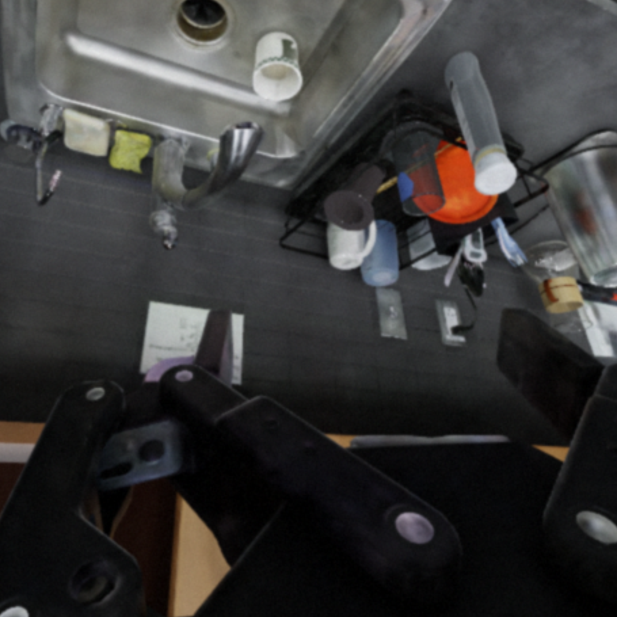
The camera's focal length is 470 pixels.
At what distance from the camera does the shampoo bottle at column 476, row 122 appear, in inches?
24.4 in
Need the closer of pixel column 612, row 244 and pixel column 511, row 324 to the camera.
pixel column 511, row 324
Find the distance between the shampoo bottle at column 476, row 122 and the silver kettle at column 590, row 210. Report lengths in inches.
14.1 in
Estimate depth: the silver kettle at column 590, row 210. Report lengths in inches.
33.6 in
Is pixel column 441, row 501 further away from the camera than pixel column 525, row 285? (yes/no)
no
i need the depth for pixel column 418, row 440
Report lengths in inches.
3.8 in
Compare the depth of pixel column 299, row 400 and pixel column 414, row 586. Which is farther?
pixel column 299, row 400
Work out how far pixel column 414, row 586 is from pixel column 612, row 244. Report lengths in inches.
36.1 in
